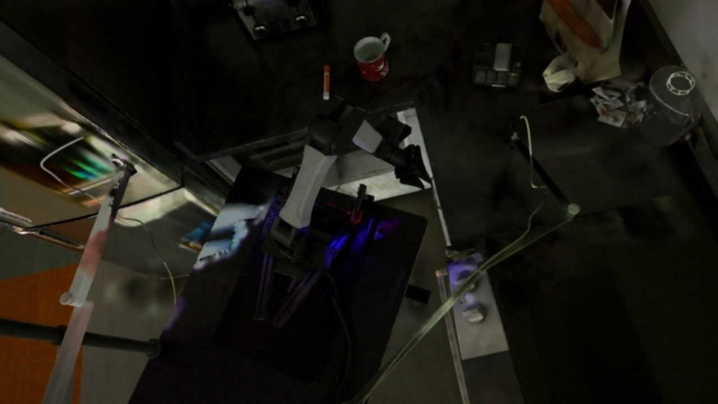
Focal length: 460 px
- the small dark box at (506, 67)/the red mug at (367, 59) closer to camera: small dark box
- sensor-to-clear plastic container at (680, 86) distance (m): 1.04
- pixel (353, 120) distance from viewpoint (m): 1.02
